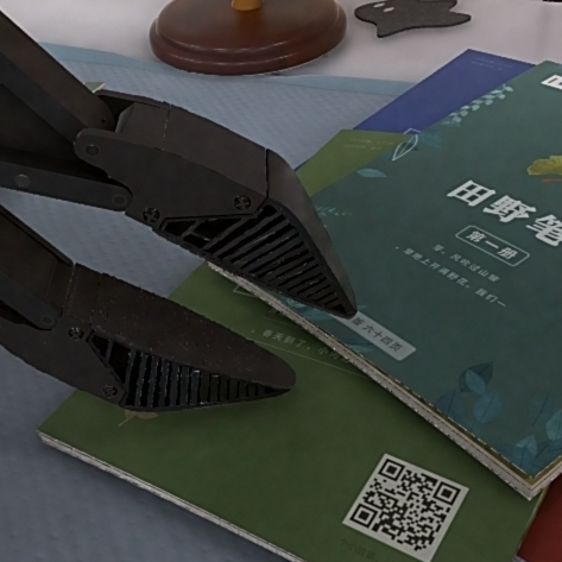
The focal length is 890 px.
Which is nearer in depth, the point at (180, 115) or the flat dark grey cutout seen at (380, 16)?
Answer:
the point at (180, 115)
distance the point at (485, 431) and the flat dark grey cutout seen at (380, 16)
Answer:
Best guess: 43.5 centimeters.
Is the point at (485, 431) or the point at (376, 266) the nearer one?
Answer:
Looks like the point at (485, 431).
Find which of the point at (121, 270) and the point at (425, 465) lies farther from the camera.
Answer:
The point at (121, 270).
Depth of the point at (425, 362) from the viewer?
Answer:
That's 29.6 centimeters.
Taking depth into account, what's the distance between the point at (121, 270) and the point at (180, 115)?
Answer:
Straight line: 17.2 centimeters.
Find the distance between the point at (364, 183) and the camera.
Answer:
That's 39.0 centimeters.
